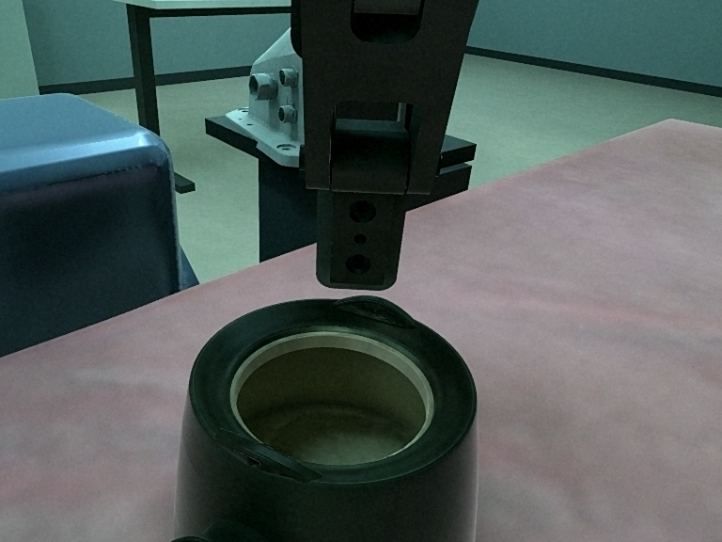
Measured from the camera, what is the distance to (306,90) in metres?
0.091

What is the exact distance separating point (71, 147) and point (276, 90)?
0.179 metres

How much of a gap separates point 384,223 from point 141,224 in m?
0.376

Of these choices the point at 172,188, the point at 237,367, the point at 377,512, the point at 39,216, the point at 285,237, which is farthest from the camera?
the point at 285,237

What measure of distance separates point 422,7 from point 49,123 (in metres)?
0.462

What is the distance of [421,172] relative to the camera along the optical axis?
0.106m

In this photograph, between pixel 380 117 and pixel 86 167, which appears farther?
pixel 86 167

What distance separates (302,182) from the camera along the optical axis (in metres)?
0.495

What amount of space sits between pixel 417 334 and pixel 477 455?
1.67 inches

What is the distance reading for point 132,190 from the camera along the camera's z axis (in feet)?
1.459

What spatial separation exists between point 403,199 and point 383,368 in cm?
8.7

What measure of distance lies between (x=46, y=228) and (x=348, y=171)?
1.236 feet

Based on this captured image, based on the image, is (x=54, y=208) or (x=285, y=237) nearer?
(x=54, y=208)

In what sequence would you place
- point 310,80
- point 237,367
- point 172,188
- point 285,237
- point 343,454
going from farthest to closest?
point 285,237
point 172,188
point 343,454
point 237,367
point 310,80

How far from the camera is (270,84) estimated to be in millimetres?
495

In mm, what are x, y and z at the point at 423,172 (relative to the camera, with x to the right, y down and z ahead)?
(11, -18, 106)

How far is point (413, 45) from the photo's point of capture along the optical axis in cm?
8.5

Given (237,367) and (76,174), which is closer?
(237,367)

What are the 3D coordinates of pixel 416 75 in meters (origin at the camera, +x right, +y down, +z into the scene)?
(0.009, -0.030, 0.089)

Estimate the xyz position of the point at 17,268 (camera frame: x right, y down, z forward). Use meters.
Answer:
(-0.251, -0.002, 0.402)

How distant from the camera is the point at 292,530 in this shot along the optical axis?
13.2cm

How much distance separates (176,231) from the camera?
499 mm

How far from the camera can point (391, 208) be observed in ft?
0.439
